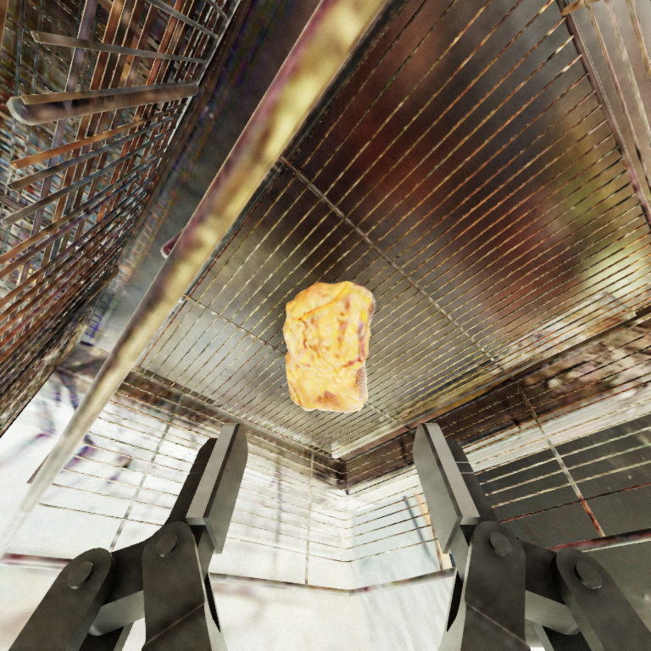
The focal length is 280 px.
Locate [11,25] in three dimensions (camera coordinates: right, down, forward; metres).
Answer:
(-0.128, -0.123, 0.115)

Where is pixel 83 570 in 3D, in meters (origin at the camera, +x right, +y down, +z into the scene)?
(-0.059, 0.060, 0.069)

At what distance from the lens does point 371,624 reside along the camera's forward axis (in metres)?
0.436

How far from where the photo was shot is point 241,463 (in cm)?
11.3

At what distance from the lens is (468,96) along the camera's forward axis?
0.428 ft

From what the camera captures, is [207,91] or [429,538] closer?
[207,91]

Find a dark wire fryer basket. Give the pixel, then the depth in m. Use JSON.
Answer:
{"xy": [32, 333], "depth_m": 0.098}

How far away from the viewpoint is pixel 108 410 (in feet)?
0.750

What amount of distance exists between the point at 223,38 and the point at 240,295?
129 mm

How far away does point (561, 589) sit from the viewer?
2.72 inches

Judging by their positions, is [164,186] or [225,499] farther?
[164,186]

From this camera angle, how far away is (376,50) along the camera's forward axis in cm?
12.0

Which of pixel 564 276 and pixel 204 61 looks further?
pixel 564 276

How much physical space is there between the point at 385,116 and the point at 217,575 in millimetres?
297

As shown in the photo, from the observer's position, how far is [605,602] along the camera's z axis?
0.065 metres

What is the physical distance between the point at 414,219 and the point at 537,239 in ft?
0.266

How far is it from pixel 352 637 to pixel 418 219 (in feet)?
1.213

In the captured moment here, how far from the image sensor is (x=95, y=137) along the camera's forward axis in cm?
6.1
